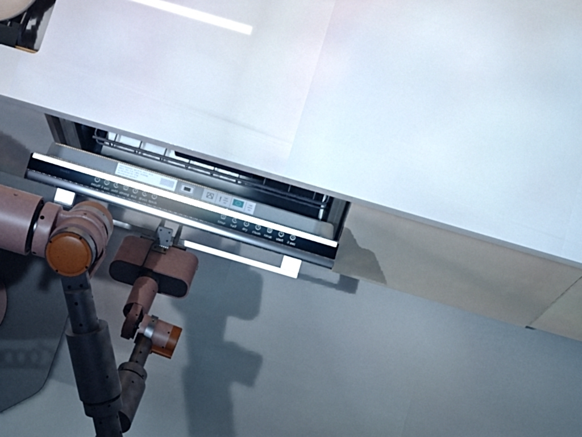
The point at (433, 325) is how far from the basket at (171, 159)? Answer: approx. 75cm
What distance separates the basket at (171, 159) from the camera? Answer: approx. 356cm
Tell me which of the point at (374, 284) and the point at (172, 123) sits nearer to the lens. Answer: the point at (172, 123)
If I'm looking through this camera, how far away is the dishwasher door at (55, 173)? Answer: approx. 312cm
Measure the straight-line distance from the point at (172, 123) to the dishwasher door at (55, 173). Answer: approx. 25cm
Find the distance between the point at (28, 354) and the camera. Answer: approx. 378cm
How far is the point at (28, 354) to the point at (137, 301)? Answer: approx. 93cm
